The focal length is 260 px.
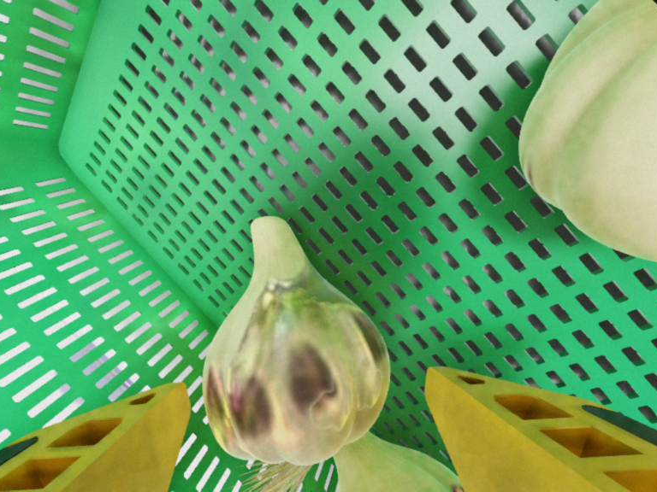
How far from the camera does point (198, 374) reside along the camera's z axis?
0.393 ft

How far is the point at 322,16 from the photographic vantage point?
0.081m

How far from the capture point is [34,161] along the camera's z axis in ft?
0.366

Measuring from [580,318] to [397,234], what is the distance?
0.064 meters

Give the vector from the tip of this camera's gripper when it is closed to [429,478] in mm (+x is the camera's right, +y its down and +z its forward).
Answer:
(46, 43, 19)

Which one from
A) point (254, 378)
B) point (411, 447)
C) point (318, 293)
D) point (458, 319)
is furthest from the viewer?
point (411, 447)

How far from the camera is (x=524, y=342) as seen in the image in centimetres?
10.4

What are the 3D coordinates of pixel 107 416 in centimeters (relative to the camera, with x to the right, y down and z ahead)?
(-5.9, 4.4, 5.9)

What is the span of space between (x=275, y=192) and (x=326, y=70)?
46 millimetres

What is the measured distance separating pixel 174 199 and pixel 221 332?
0.076 m

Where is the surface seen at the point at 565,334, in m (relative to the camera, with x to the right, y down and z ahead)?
(0.079, 0.030, 0.100)

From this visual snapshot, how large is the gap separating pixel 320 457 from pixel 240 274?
81 millimetres

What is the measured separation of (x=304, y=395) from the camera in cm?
6.1

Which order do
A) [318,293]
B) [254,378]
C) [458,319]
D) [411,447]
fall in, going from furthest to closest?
[411,447] > [458,319] > [318,293] > [254,378]

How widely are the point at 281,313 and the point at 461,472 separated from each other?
0.067 meters

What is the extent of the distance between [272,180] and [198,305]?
0.086 meters

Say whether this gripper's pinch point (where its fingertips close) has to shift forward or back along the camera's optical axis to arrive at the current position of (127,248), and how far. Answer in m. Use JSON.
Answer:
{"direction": "forward", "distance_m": 0.036}

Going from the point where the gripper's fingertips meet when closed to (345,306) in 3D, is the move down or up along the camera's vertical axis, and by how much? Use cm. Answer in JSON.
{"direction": "up", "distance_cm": 3.0}

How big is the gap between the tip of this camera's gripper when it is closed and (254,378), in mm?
32

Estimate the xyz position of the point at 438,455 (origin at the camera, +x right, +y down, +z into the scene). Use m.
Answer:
(0.050, 0.102, 0.133)

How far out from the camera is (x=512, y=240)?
3.66 inches

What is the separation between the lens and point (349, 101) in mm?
87

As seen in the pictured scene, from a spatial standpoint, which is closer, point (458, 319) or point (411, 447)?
point (458, 319)

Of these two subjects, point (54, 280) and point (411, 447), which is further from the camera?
point (411, 447)

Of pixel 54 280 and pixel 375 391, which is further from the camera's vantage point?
pixel 54 280

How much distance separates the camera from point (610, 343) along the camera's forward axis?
0.098m

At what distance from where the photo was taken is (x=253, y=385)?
0.061m
